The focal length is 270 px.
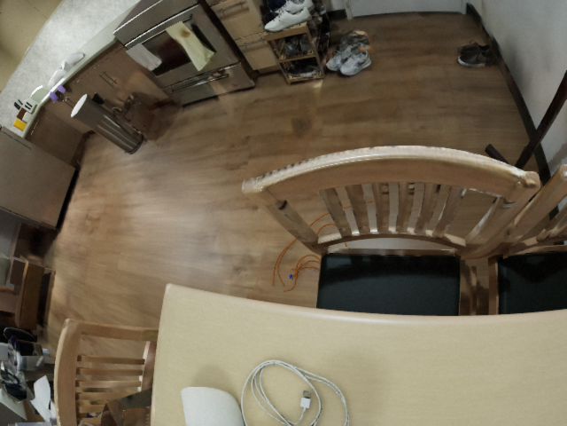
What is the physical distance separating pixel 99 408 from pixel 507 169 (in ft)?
3.730

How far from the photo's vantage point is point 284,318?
437 mm

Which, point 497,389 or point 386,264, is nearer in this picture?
point 497,389

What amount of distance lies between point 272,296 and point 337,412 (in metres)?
0.924

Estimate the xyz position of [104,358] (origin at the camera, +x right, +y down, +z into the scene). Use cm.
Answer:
(-54.0, 44.1, 62.0)

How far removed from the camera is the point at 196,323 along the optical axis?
49.5 cm

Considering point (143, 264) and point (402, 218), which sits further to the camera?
point (143, 264)

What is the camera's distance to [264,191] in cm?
42.0

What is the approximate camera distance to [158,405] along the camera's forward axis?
18.06 inches

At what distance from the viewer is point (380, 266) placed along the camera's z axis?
0.681m

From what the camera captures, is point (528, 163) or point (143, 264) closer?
point (528, 163)

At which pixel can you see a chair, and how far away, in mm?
(368, 271), 690 mm

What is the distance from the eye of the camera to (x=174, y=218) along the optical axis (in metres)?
1.675

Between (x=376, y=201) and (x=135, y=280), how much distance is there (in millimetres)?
1727

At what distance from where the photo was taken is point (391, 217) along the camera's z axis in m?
1.174

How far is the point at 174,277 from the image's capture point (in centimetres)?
151.7

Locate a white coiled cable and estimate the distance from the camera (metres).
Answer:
(305, 404), 0.363 metres

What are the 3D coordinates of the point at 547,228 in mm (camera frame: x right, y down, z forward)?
(602, 35, 416)

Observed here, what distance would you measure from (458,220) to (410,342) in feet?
3.036
